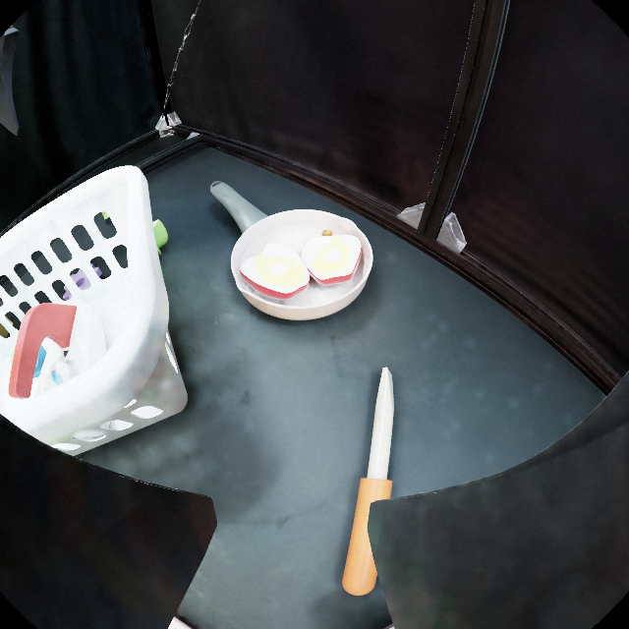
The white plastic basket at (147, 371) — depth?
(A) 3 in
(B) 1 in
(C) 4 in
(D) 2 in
(C) 4 in
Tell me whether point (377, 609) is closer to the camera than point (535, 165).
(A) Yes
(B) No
(A) Yes
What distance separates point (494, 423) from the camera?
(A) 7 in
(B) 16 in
(A) 7 in
